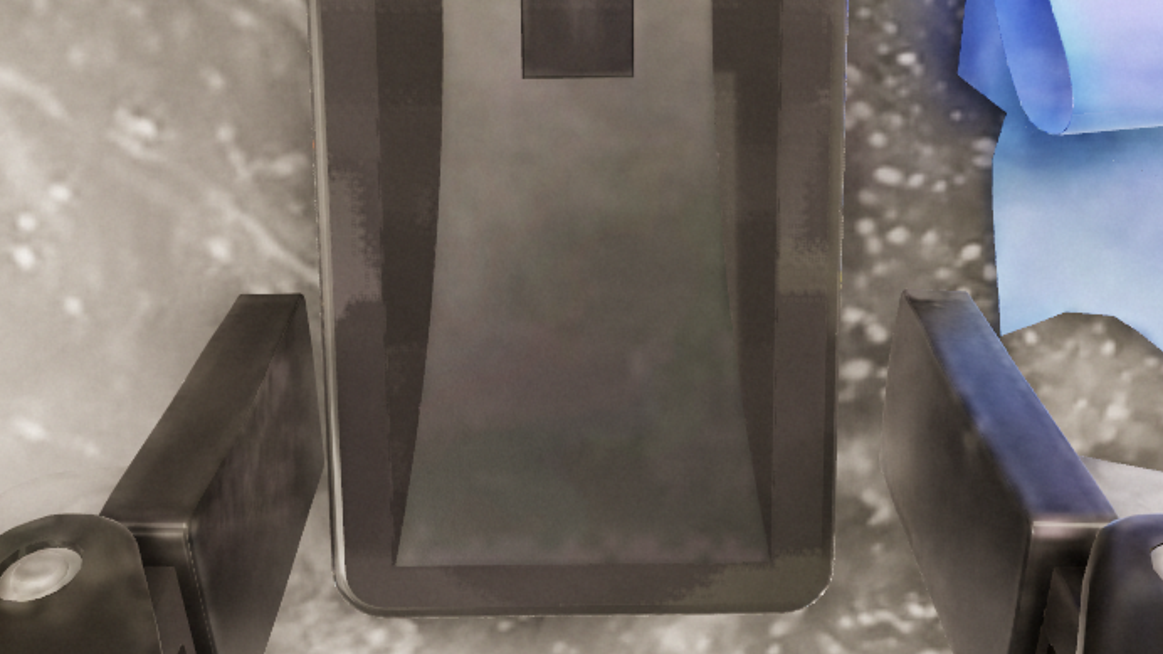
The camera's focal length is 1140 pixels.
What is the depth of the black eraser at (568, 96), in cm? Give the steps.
True size ≈ 4.7 cm
Opposite edges: (310, 96), (844, 96)
Size in the image = 844 − 310 = 534 px
Distance from the camera = focal length × true size ÷ size in the image = 1140 × 4.7 ÷ 534 = 10.0 cm
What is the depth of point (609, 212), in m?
0.104
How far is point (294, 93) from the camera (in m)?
0.129
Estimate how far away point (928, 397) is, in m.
0.103
